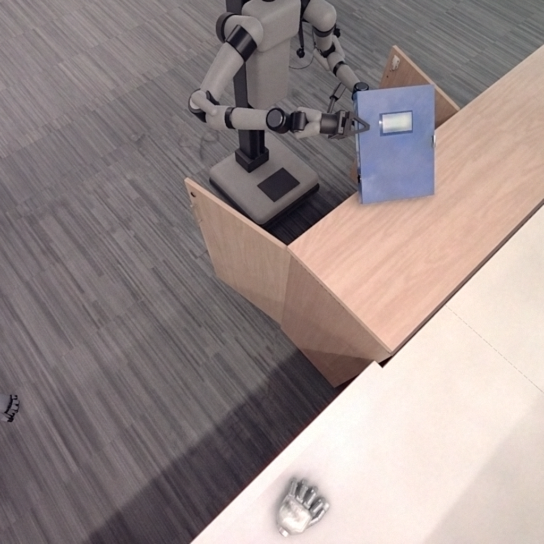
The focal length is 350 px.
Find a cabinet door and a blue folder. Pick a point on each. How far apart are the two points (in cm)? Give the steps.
Cabinet door: pixel (236, 237), depth ≈ 125.8 cm
Blue folder: pixel (383, 174), depth ≈ 105.7 cm
Gap across the image ≈ 49.3 cm
Depth gap = 125.8 − 105.7 = 20.1 cm
Straight-line distance = √(gap across the image² + depth gap²) = √(49.3² + 20.1²) = 53.2 cm
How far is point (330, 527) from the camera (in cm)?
88.5
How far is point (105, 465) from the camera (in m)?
1.586
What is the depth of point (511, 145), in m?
1.217
